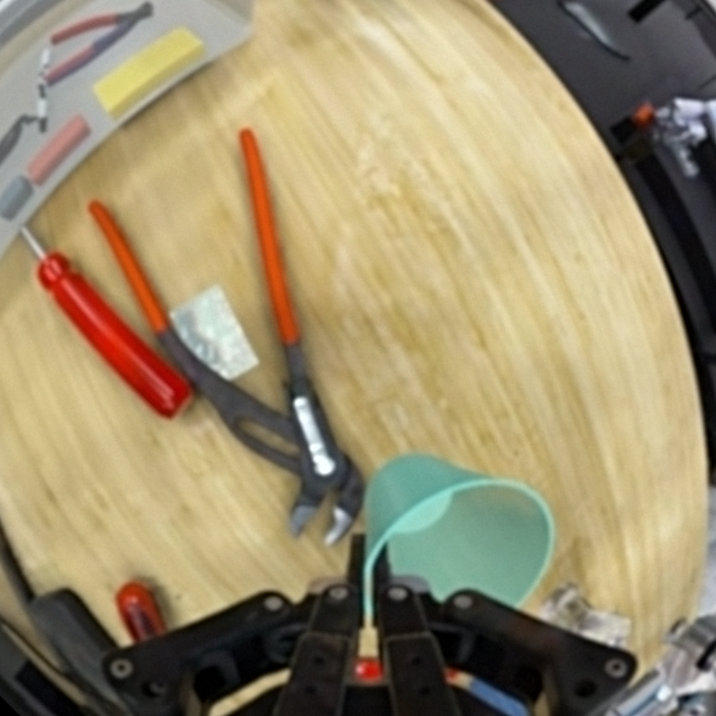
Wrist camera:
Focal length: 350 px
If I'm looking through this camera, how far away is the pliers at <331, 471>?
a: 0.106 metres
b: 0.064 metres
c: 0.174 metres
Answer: c
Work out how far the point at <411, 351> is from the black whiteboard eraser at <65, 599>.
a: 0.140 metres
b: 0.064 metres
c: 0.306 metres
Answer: c
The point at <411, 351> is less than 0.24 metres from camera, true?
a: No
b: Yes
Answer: b
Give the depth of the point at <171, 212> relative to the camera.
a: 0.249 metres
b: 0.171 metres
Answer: b
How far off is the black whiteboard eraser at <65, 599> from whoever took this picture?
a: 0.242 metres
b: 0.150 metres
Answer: b
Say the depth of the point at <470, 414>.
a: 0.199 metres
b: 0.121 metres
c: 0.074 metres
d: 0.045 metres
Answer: a
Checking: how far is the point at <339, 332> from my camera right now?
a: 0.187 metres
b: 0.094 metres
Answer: a
